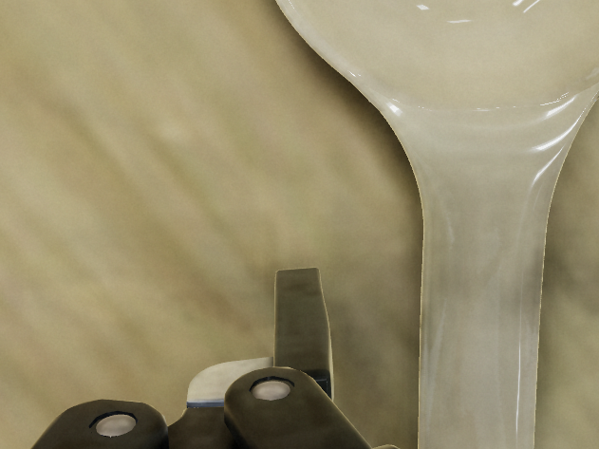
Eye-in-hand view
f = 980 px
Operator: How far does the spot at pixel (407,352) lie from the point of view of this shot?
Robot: The spot at pixel (407,352) appears at a camera distance of 18.1 cm.
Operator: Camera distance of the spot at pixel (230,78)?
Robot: From the lens, the spot at pixel (230,78) is about 16.2 cm away.
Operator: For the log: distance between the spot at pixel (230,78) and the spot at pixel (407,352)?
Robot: The estimated distance from the spot at pixel (407,352) to the spot at pixel (230,78) is 5.9 cm.
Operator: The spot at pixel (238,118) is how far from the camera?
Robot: From the lens, the spot at pixel (238,118) is about 16.5 cm away.
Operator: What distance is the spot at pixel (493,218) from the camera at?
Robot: The spot at pixel (493,218) sits 14.7 cm from the camera.
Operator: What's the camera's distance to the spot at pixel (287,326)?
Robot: Along the camera's viewing axis, the spot at pixel (287,326) is 14.3 cm out.
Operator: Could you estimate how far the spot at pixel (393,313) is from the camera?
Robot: The spot at pixel (393,313) appears at a camera distance of 17.8 cm.
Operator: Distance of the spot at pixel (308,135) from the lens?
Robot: From the lens, the spot at pixel (308,135) is about 16.6 cm away.
